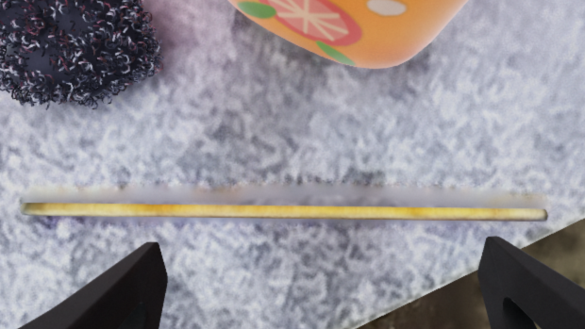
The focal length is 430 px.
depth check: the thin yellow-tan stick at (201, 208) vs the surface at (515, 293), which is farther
the thin yellow-tan stick at (201, 208)
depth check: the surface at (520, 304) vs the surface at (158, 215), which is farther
the surface at (158, 215)
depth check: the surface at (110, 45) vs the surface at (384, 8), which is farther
the surface at (110, 45)
